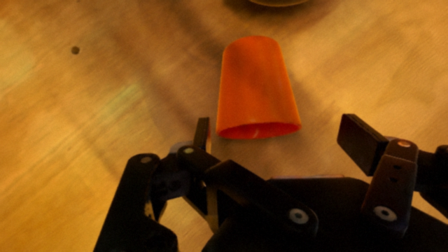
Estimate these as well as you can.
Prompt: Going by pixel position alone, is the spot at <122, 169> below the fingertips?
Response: yes

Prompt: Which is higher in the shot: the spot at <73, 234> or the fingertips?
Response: the fingertips

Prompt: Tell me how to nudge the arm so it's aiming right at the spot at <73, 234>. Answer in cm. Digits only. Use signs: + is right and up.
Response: -18.9, -14.1

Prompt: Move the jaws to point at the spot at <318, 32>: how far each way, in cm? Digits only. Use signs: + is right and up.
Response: 7.7, 4.5

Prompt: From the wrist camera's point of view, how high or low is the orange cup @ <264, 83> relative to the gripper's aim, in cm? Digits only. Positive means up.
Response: 1.5

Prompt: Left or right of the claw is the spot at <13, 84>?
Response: left

